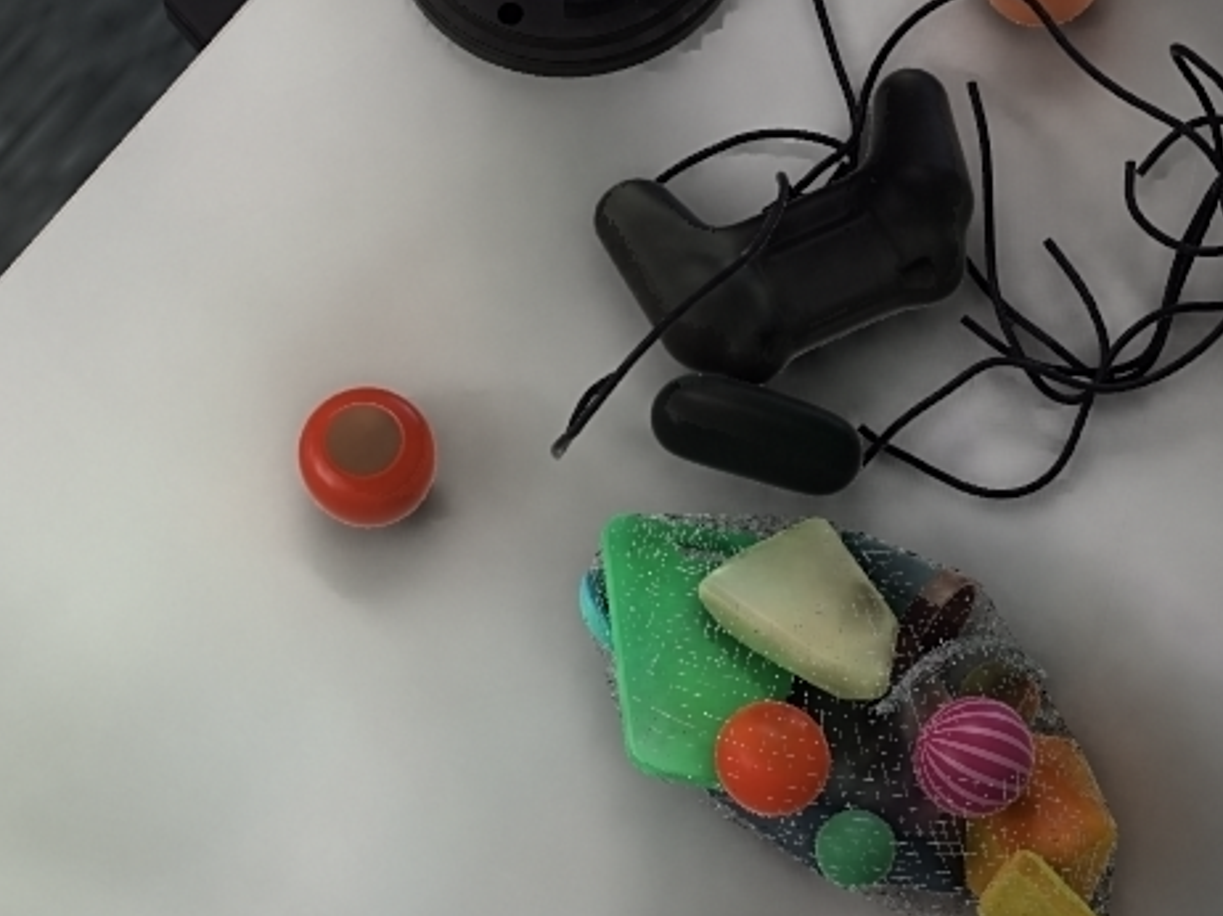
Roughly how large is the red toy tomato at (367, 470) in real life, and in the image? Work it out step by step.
Physical span ≈ 5.8 cm
Opposite edges: (367, 386), (367, 526)
Span in pixels = 526 - 386 = 140 px
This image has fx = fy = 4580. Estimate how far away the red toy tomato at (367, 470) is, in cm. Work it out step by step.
Depth = focal length * physical span / span in pixels = 4580 * 5.8 / 140 = 189.7 cm
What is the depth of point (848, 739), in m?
1.812
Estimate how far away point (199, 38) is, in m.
2.765
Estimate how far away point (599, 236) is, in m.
1.916
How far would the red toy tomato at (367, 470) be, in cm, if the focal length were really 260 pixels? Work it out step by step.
Depth = focal length * physical span / span in pixels = 260 * 5.8 / 140 = 10.8 cm
